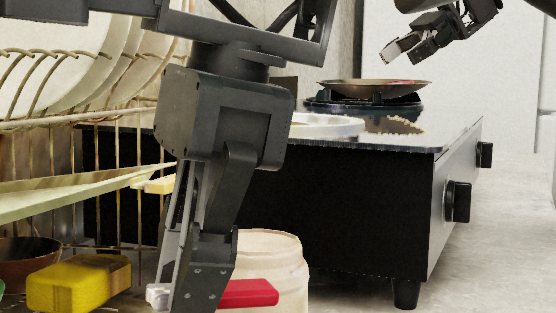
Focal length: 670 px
Of the silver burner ring at 327,121 and the wire dish rack at 34,122, nearest the camera position is the wire dish rack.
Between the point at 219,229 and the yellow sponge at 91,281, the object deeper in the scene is the yellow sponge at 91,281.
The point at 89,294 is at a depth of 603 millimetres.
As for the point at 430,46 and the drip tray at 22,196, the farther away is the point at 430,46.
Measured point to point, the point at 89,294 and the yellow sponge at 91,281 are 12 millimetres apart.
The nearer to the camera, of the point at 57,40 and the point at 239,287, is the point at 239,287.
